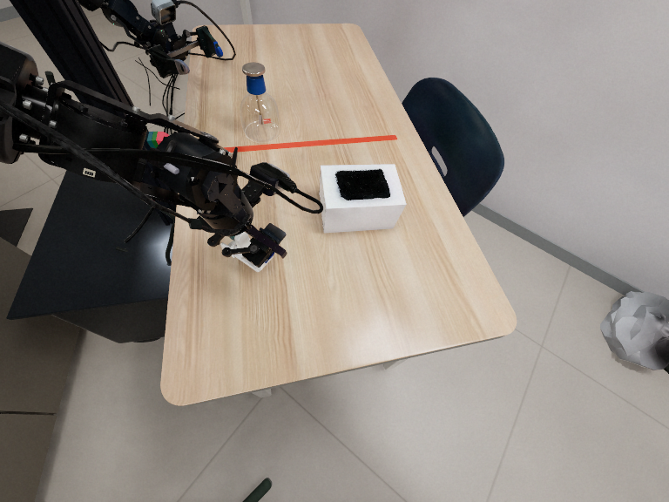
* **the blue stopper seen at <254, 78> depth value:** 59.9 cm
* **the white box seen at <362, 213> depth value:** 54.2 cm
* **the clear flask seen at <264, 109> depth value:** 64.1 cm
